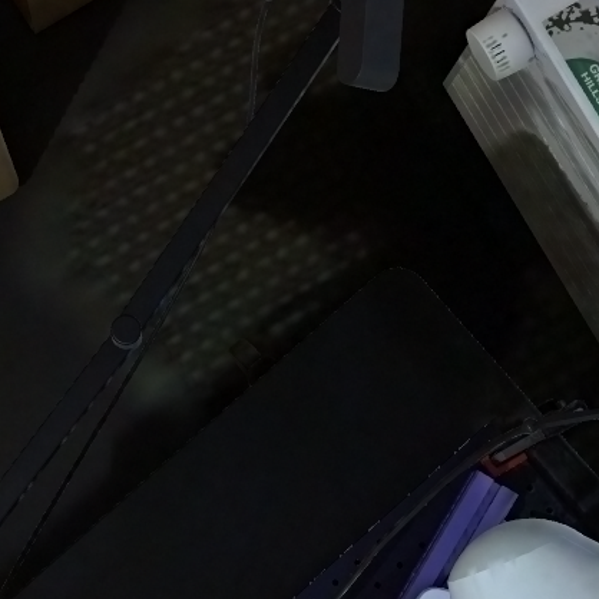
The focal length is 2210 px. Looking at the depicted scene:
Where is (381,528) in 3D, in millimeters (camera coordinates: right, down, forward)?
(70, 194, 1886)

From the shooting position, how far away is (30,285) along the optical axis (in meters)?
2.650

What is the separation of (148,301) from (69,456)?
3.573 ft

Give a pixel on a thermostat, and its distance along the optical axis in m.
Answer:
(509, 50), 2.105 m

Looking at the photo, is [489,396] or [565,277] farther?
[565,277]

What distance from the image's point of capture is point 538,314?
268.5 centimetres

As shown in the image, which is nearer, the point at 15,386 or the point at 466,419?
the point at 466,419

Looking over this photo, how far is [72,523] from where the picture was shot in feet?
8.599

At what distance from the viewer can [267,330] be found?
2662 millimetres

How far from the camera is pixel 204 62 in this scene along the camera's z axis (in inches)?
106.07

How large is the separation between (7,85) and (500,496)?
106.2 cm

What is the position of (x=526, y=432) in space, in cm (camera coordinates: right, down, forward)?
(15.9, 9.3, 155.9)

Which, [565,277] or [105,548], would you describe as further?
[565,277]

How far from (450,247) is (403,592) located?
2.933ft

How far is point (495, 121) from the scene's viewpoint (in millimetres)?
2407

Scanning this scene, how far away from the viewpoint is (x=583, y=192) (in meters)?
2.235

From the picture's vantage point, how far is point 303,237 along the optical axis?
2.677 m

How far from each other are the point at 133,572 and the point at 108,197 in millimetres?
868
